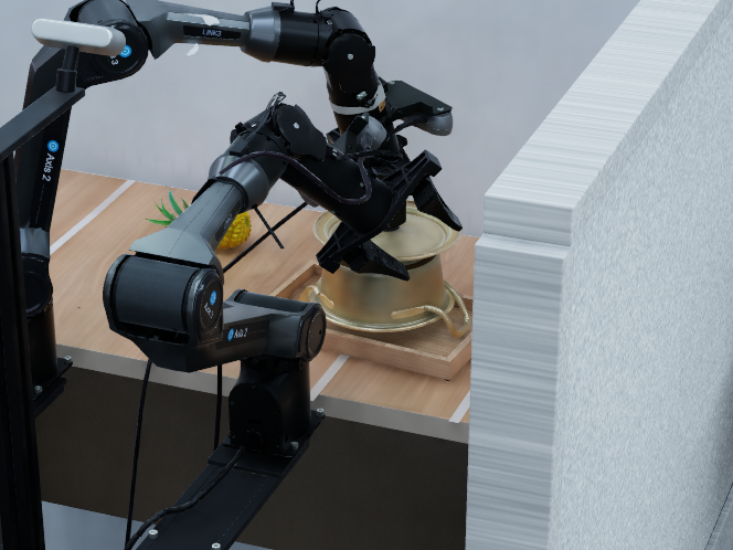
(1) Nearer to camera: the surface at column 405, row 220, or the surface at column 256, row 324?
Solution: surface at column 256, row 324
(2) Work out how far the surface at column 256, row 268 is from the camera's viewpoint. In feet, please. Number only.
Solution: 8.6
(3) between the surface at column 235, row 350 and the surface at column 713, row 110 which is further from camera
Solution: surface at column 235, row 350
